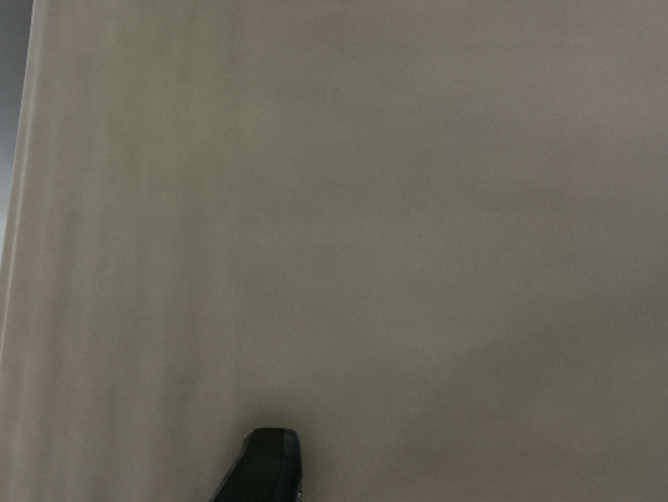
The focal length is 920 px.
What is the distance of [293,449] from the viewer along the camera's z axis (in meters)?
0.107

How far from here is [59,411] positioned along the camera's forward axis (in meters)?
0.142

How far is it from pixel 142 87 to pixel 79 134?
14 mm

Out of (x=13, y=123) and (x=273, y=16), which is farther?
(x=13, y=123)

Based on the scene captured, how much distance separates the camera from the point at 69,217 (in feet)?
0.490

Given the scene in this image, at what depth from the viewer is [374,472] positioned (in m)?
0.130

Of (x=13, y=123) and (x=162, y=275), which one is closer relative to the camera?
(x=162, y=275)

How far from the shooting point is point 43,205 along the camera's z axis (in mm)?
155

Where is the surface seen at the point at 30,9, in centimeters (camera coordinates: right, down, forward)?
(-7.1, -5.7, 21.4)

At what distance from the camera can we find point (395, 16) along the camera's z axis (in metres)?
0.145

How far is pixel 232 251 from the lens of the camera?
13.8 cm

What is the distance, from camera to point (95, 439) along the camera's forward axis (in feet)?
0.447

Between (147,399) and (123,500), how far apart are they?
0.58 inches

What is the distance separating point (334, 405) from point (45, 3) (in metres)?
0.095

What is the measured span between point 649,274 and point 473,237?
2.6 centimetres

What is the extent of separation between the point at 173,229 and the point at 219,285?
0.038 ft

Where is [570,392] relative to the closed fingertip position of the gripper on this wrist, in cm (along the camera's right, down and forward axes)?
(-1.2, -1.2, 1.4)

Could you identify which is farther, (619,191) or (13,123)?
(13,123)

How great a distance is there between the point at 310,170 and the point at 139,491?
0.176 feet

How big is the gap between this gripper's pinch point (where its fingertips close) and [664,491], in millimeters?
11

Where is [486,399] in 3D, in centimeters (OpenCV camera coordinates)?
(2.2, 2.1, 13.2)

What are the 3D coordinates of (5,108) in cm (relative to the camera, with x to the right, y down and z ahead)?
(-10.5, -4.5, 28.9)

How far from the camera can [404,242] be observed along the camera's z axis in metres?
0.137
